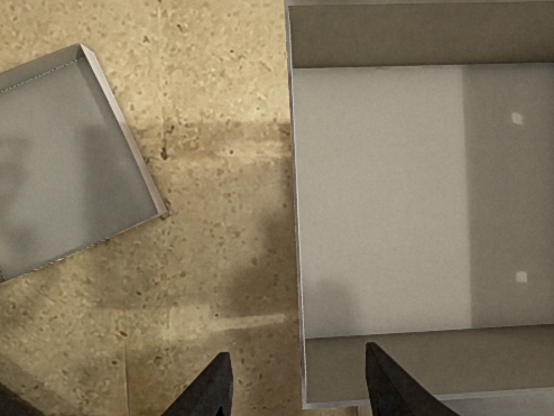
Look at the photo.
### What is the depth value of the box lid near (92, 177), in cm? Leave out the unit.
38.9

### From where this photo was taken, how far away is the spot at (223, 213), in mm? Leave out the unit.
381

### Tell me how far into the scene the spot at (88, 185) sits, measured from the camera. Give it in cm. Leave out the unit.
38.9

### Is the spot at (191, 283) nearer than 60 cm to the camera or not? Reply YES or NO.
YES

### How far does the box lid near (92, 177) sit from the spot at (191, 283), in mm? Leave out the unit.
165

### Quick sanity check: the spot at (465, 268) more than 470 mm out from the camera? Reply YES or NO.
NO

